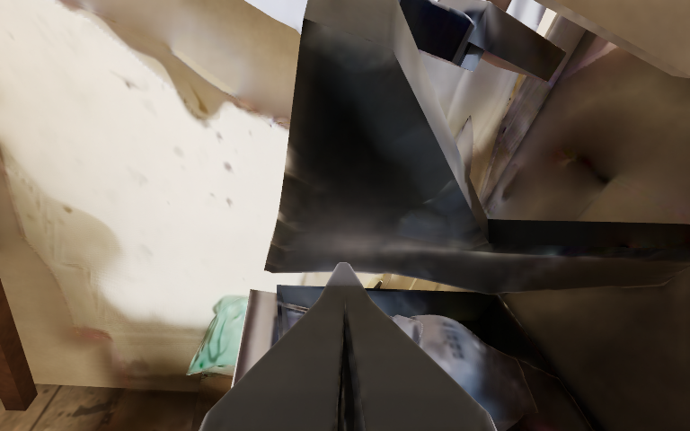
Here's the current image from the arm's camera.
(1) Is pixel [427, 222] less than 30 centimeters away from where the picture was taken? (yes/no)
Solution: yes
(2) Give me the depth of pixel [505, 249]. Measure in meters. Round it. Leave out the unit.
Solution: 0.20
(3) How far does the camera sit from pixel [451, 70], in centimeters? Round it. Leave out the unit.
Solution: 43
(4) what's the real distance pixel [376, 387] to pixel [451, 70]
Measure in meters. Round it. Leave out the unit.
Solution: 0.48
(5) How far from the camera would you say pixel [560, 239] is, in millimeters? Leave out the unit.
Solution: 191
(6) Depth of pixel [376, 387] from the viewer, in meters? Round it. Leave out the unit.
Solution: 0.05
